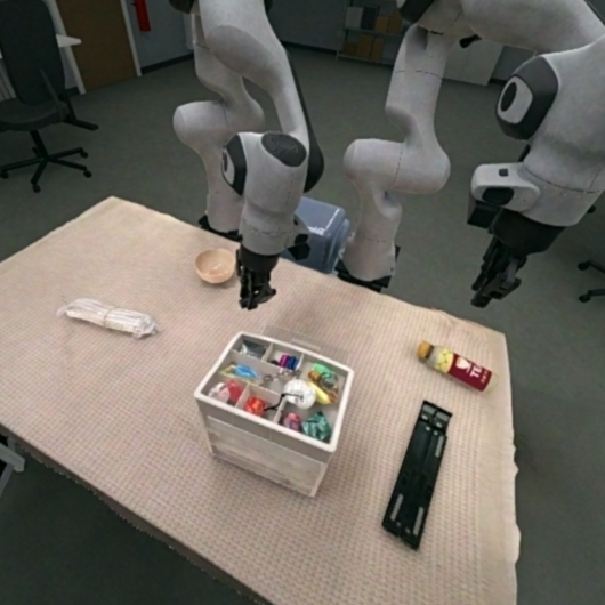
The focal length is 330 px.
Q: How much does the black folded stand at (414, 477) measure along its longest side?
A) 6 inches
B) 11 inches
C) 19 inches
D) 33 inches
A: B
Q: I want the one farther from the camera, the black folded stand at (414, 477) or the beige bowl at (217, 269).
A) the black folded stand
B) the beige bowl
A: B
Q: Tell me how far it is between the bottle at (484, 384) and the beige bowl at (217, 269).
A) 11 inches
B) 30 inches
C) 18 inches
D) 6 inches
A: B
